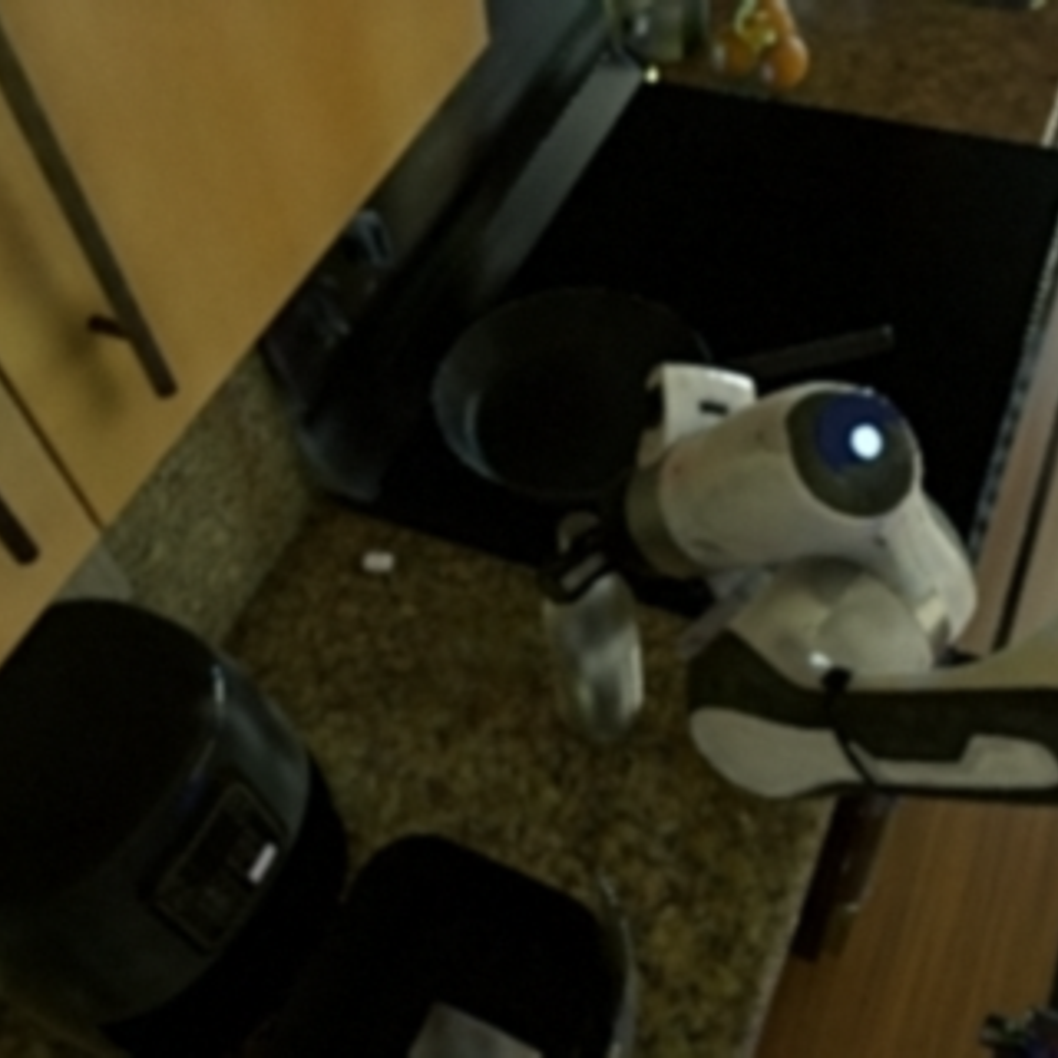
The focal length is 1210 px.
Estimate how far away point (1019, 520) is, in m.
2.246
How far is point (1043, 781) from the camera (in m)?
0.498
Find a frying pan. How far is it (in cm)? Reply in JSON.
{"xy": [547, 381], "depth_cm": 130.5}
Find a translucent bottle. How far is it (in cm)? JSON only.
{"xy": [580, 666], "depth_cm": 99.0}
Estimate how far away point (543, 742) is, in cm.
110.5
